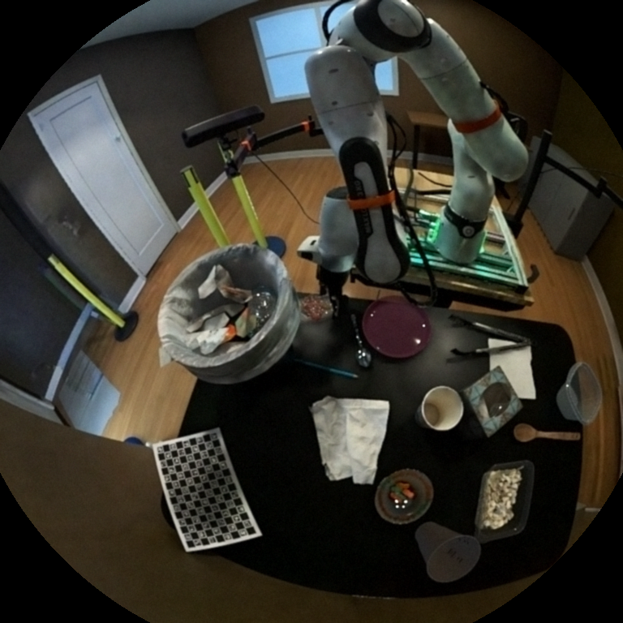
> Verify: the tall grey cup at (x=439, y=543) has smaller depth from the camera than the purple plate at (x=387, y=327).
[A] Yes
[B] No
[A]
> Out of the paper cup at (x=441, y=408) and the small shiny bowl at (x=418, y=481), which one is the farther away?
[A] the small shiny bowl
[B] the paper cup
[B]
> Determine the distance from the spot at (x=278, y=333) to the clear plastic container at (x=566, y=403).
[A] 1432 millimetres
[B] 769 millimetres
[B]
> In this image, is the crumpled white napkin at (x=345, y=424) over 210 millimetres away from the camera?
[A] No
[B] Yes
[B]
> How far away does the clear plastic container at (x=566, y=403) sit from the point where this was shot?
[A] 683 millimetres
[B] 351 millimetres
[B]
> I'm trying to figure out if the spot at (x=504, y=397) or the spot at (x=251, y=229) is closer to the camera. Which?
[A] the spot at (x=504, y=397)
[B] the spot at (x=251, y=229)
[A]
> Need the farther of the spot at (x=466, y=174) and the spot at (x=353, y=332) from the camera.
[A] the spot at (x=353, y=332)
[B] the spot at (x=466, y=174)
[A]
> Now determine: the spot at (x=301, y=418) or the spot at (x=278, y=333), which is farther from the camera?
[A] the spot at (x=278, y=333)
[B] the spot at (x=301, y=418)
[B]
